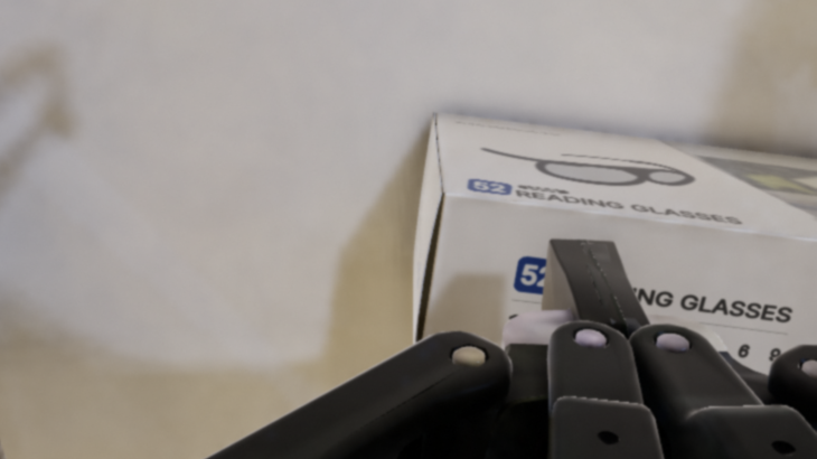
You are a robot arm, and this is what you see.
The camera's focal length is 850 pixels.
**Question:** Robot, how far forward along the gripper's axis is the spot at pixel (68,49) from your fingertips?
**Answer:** Around 0.117 m forward.

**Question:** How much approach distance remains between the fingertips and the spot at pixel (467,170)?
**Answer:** Something like 0.058 m.

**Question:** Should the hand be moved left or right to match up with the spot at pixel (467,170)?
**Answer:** Going by the photo, left.

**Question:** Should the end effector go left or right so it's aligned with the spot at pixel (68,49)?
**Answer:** It's left for the spot at pixel (68,49).

